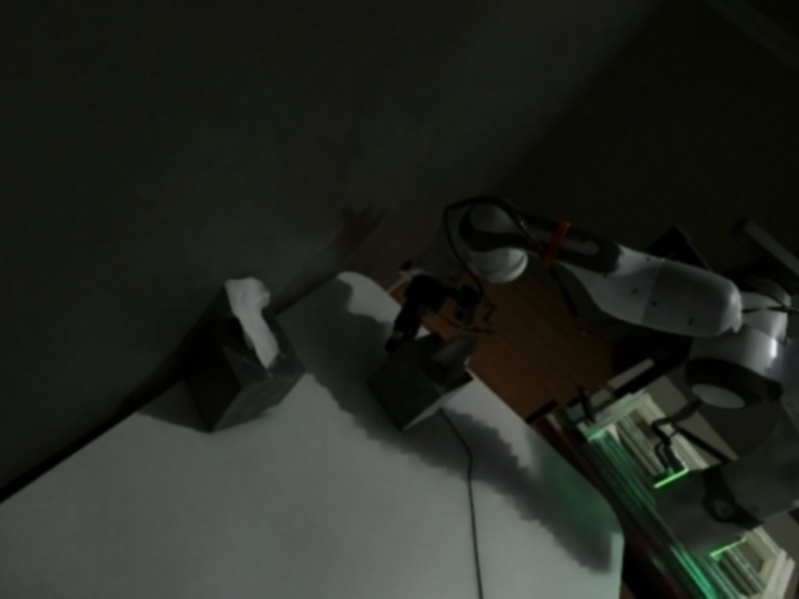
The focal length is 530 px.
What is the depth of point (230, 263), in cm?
64.0
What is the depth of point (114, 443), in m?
0.679
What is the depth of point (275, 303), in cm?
97.3
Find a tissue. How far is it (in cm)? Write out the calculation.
Pixel: (250, 301)
Edges: (244, 279), (269, 363)
Apparent size = √((269 − 244)² + (363 − 279)²) = 88 px
Physical size ≈ 12.3 cm
Distance from the camera = focal length × physical size / apparent size = 530 × 12.3 / 88 = 74.1 cm
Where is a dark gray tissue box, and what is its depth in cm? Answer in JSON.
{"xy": [210, 380], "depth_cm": 73.6}
